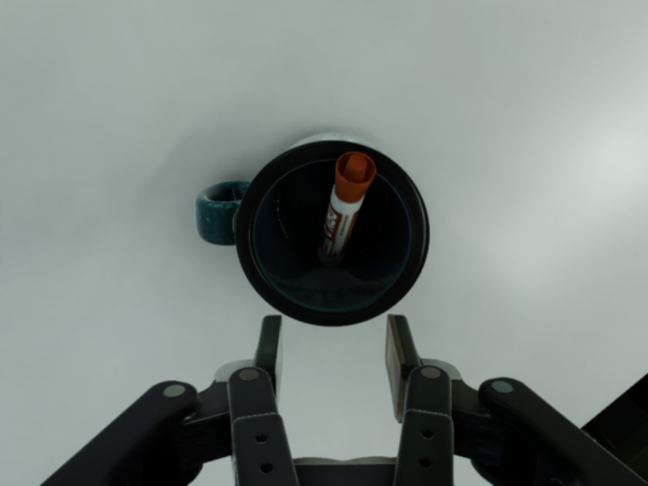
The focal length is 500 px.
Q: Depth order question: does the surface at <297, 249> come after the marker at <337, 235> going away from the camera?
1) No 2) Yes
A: 2
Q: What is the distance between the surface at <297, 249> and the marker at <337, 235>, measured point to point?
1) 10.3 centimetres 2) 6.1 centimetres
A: 2
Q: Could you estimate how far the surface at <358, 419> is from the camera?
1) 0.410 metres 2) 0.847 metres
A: 1
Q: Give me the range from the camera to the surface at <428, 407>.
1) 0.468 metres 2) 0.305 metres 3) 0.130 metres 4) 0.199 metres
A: 3
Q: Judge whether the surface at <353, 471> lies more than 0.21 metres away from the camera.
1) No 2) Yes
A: 1
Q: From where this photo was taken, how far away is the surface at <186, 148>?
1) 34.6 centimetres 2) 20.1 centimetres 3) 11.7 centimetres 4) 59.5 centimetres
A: 1
